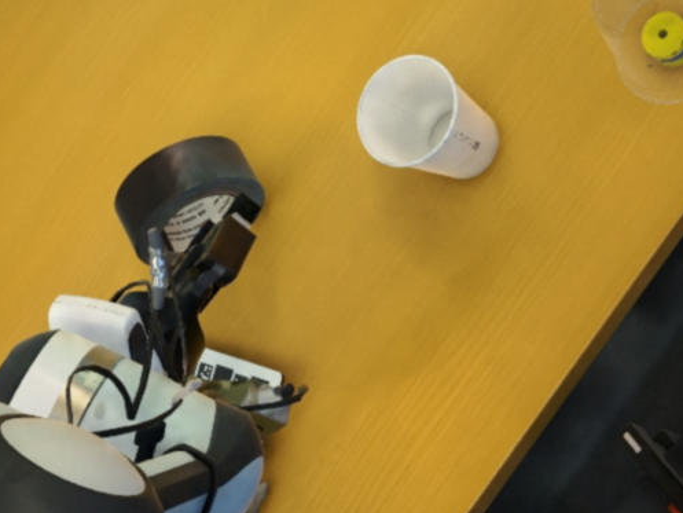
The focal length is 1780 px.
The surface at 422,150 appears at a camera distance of 1.5 m.
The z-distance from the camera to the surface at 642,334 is 2.4 m.
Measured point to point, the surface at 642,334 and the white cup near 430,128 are 1.0 m apart.
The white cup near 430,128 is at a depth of 1.5 m.
